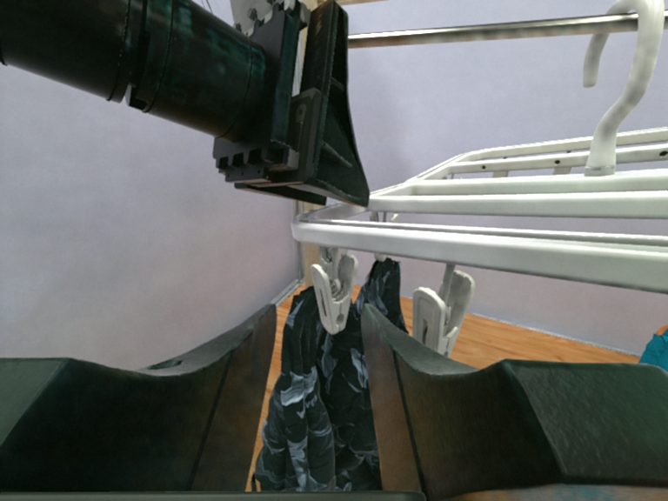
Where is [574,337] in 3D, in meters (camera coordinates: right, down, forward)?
(0.642, 0.233, 0.755)

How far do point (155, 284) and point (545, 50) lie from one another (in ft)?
2.905

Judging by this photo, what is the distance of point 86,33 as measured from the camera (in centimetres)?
10.4

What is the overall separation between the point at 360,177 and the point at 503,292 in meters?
0.746

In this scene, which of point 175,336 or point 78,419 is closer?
point 78,419

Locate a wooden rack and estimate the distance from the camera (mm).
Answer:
(556,23), 190 mm

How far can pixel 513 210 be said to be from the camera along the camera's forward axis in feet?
0.571

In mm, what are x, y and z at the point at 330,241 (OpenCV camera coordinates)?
(-2, -5, 161)

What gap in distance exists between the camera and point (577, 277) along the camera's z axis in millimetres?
87

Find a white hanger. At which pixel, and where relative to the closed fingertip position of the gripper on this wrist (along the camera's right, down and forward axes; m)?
[470, 244], offset (0.059, -0.027, -0.034)

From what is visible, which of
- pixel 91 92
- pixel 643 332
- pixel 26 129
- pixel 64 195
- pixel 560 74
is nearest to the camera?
pixel 91 92

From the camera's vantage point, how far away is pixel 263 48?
156 millimetres

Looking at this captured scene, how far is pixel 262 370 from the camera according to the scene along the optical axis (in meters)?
0.119

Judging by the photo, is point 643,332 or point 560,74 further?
point 643,332

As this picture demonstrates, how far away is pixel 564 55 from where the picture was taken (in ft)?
1.832

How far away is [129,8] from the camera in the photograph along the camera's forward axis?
108 millimetres

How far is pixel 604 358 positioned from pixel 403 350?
0.878 metres

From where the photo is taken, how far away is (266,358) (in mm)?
126

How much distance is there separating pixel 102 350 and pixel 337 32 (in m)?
0.559
